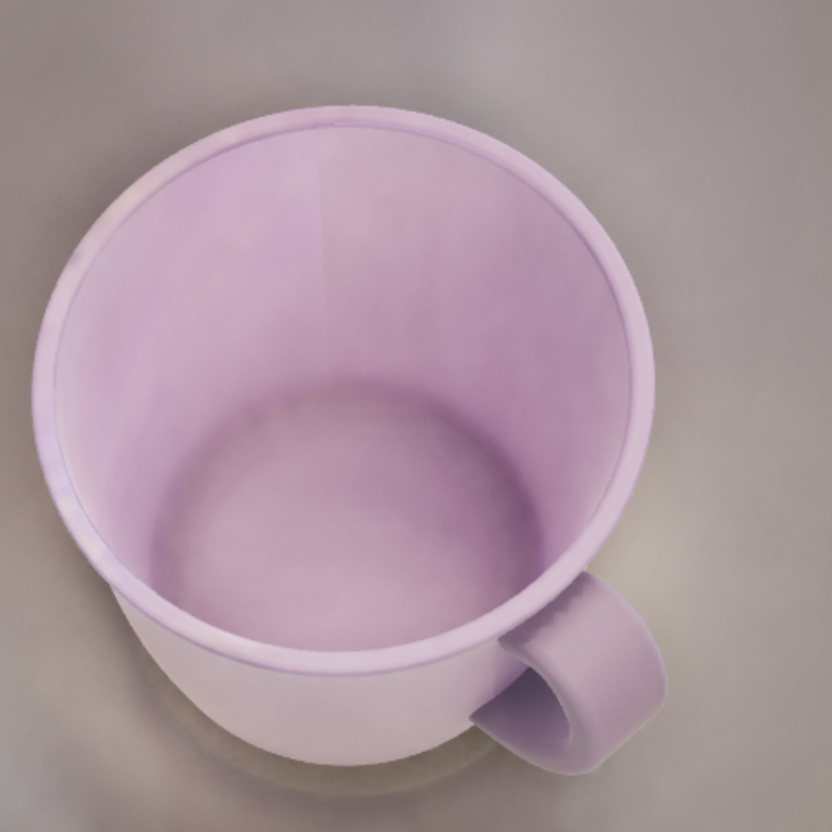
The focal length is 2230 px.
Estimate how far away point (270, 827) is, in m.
0.23
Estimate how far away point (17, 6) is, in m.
0.23
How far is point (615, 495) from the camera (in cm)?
18.3
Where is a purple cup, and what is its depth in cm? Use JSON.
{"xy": [258, 327], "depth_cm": 22.7}
